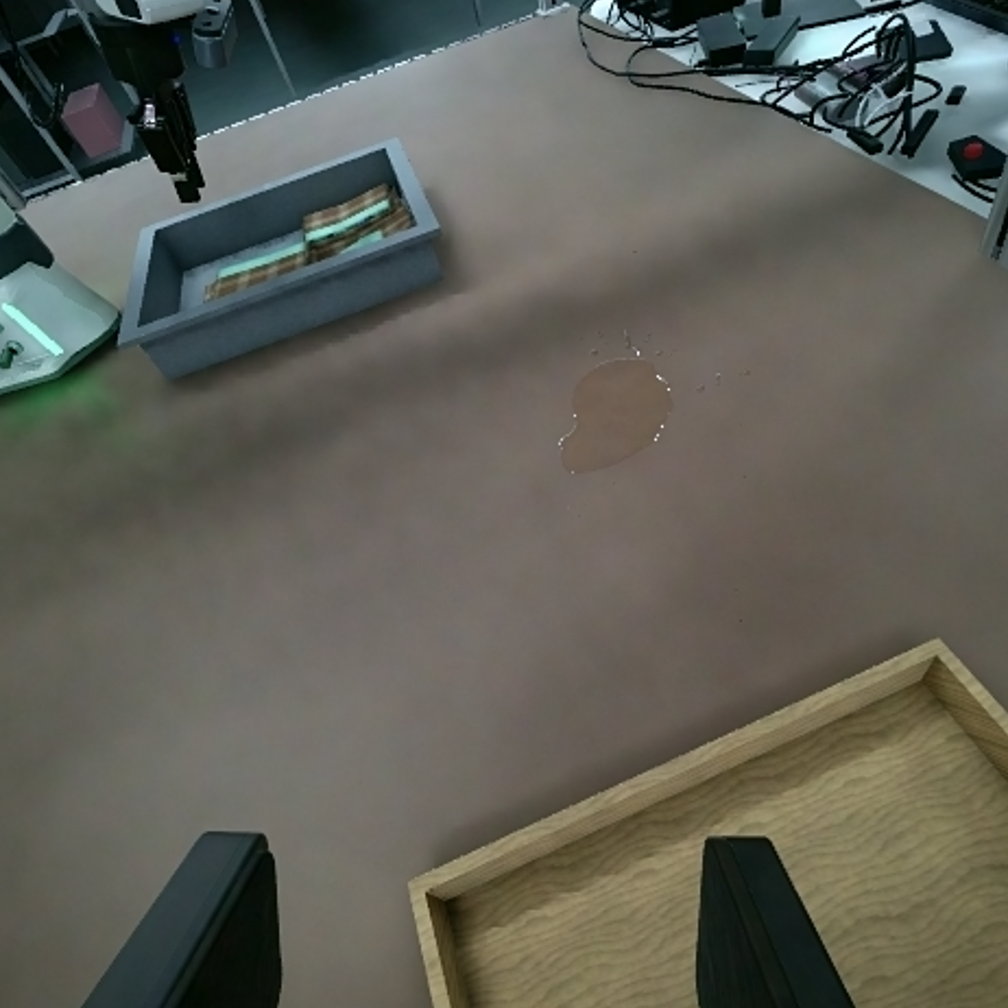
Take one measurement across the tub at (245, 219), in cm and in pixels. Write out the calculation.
Physical size ≈ 38.1 cm
Edge pixels: (122, 316), (429, 204)
Apparent size = √((429 − 122)² + (316 − 204)²) = 327 px
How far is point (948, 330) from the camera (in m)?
0.57
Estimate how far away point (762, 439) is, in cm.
53.6
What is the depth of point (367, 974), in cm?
36.2
